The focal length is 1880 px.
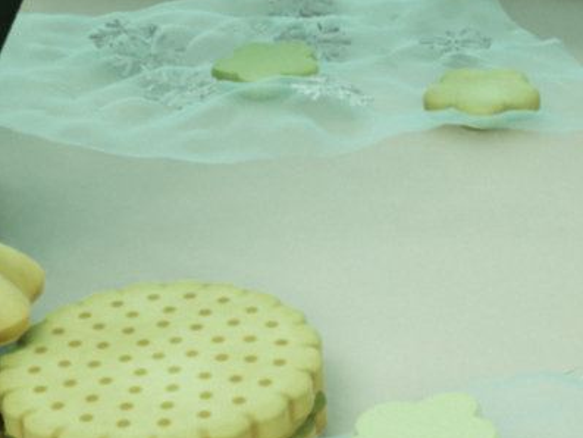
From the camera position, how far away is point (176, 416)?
0.25 m

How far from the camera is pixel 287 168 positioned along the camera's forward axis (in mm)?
341

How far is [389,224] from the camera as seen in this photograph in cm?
31.8

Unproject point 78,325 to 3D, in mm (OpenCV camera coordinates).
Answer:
(-31, 15, 270)

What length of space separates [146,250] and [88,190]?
0.03m

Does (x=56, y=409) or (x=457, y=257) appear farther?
(x=457, y=257)

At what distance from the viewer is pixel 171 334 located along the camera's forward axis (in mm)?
266

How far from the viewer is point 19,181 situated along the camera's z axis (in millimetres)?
344

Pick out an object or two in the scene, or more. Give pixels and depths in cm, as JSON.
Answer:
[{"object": "clear wrapper", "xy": [351, 31], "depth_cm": 39.1}, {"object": "small flower shaped cookie", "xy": [508, 84], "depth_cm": 35.6}, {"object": "round cookie", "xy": [85, 379], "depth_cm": 25.7}]

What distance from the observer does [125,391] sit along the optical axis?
253mm

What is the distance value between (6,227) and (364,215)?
6.3 centimetres

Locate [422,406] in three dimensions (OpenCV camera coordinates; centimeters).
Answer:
(1.7, 2.5, 24.9)

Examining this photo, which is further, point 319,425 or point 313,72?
point 313,72

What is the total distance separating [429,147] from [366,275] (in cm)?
5.0

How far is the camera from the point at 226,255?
12.28 inches

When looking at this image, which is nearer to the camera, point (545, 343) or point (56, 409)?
point (56, 409)

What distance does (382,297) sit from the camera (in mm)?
295
